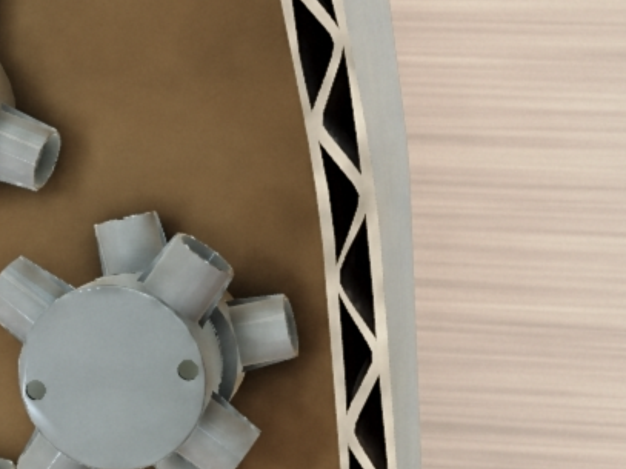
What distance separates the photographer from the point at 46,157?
0.387 meters

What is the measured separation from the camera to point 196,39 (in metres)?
0.382

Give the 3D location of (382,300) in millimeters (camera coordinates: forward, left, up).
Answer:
(55, -4, -4)

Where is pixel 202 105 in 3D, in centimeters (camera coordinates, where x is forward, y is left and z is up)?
(38.4, 4.0, 4.5)

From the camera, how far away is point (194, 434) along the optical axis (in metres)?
0.340

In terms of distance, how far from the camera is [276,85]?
38.1 centimetres

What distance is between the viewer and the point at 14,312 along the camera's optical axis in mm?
342

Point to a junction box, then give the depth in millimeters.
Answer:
(123, 382), 337 millimeters

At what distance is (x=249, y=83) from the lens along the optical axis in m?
0.382

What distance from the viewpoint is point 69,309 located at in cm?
33.7

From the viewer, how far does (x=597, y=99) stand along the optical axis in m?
0.378
